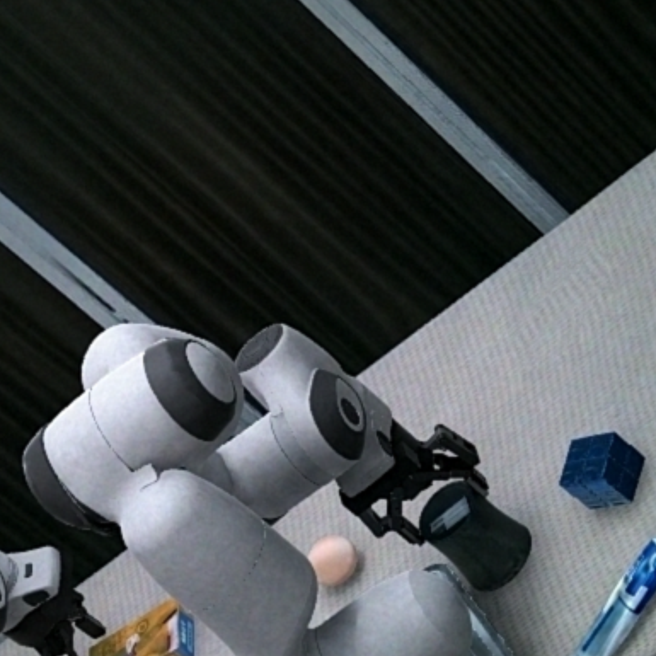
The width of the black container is 0.08 m.
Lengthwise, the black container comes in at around 0.13 m.
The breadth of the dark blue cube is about 0.08 m.
